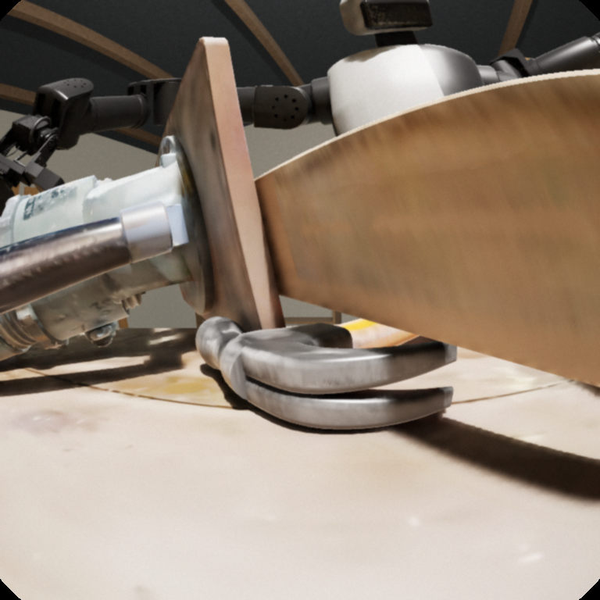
For the hammer @ column 255, row 366 and the spot at pixel column 426, row 51, whose distance to the camera is larger?
Answer: The spot at pixel column 426, row 51.
Let me know the depth of the spot at pixel column 376, row 433. In cm, please. Roughly is fine.
Answer: 8 centimeters.
Quick one: the spot at pixel column 590, row 265 or the spot at pixel column 226, row 217, which is farther out from the camera?
Answer: The spot at pixel column 226, row 217.
Say the depth of the spot at pixel column 391, row 87. In cm, please. Roughly is fine.
Answer: 33 centimeters.
The spot at pixel column 503, row 498 or the spot at pixel column 83, row 120: which one is farther away from the camera?
Answer: The spot at pixel column 83, row 120.
How far from the hammer @ column 255, row 366 is the spot at pixel column 226, row 217 in cm? Roughly is fine.
Answer: 7 centimeters.
